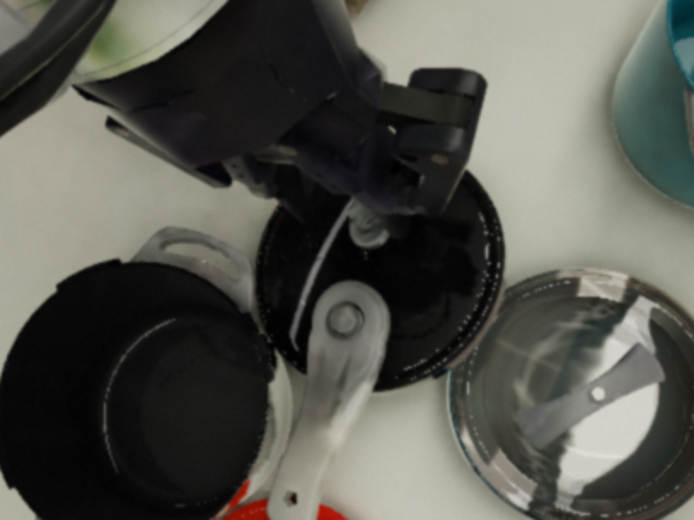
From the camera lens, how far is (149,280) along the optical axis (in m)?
0.299

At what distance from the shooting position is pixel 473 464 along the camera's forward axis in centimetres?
29.9

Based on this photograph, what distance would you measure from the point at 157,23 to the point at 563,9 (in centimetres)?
30.2

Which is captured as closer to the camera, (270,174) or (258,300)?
(270,174)

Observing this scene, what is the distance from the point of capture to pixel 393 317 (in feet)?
1.010

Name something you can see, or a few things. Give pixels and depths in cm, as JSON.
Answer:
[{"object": "black pot", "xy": [108, 375], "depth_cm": 34.5}]

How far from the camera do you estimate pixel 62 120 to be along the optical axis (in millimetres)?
388

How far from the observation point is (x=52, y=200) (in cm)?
37.6

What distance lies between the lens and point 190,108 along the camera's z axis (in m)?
0.164

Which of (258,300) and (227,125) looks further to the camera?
(258,300)

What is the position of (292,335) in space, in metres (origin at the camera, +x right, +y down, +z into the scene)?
(-0.026, 0.036, 0.325)

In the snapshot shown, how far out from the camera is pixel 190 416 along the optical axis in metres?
0.339

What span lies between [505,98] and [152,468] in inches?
10.32

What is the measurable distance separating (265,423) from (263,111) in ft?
0.418

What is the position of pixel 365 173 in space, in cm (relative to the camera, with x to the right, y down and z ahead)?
(0.6, -3.0, 24.6)

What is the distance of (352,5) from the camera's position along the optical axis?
0.382 meters

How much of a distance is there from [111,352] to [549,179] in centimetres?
24.0

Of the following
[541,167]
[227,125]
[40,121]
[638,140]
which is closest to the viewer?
[227,125]
